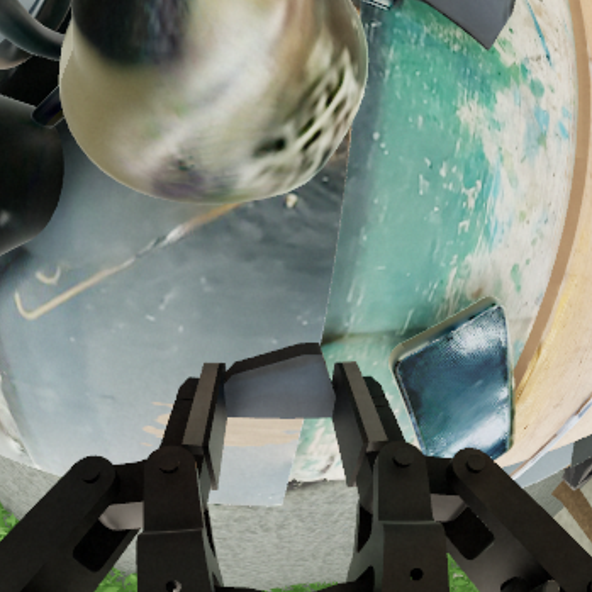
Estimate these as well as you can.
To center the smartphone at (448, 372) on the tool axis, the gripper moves 97 millimeters to the right and 30 millimeters down.
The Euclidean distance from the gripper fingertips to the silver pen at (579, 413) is 342 millimeters.
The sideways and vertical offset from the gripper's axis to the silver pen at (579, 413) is 318 millimeters to the right and 119 millimeters down.
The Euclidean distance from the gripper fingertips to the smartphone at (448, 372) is 110 millimeters.
